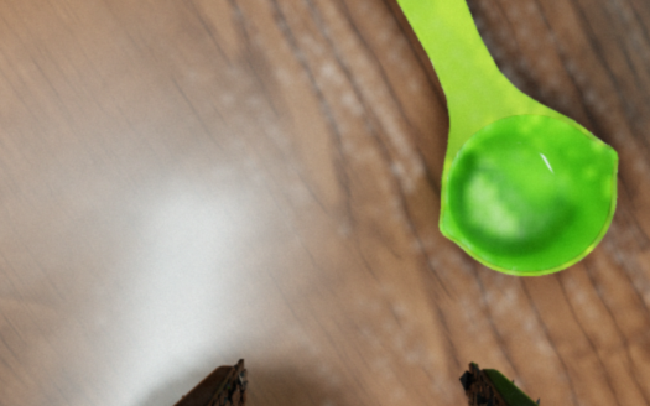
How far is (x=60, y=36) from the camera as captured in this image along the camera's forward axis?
0.511ft

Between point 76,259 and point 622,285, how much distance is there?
0.20 metres

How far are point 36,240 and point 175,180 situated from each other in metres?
0.06

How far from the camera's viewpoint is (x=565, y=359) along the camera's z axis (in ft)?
0.50

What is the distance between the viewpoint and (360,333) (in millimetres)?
159

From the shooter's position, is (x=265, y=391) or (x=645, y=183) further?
(x=265, y=391)

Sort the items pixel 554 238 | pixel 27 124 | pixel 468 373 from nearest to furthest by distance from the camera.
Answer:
pixel 468 373, pixel 554 238, pixel 27 124

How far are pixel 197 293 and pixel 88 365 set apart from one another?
55 millimetres

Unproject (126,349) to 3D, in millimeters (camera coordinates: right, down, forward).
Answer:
(-77, 57, 171)

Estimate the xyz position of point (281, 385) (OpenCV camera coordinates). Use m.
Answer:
(-0.016, 0.069, 0.166)

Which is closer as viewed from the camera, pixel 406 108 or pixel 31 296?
pixel 406 108

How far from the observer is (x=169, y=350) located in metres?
0.17

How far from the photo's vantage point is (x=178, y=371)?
0.558 feet

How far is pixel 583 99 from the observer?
0.14m

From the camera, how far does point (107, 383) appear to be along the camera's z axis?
0.17m

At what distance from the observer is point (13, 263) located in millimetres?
171

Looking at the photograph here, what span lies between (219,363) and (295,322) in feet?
0.11
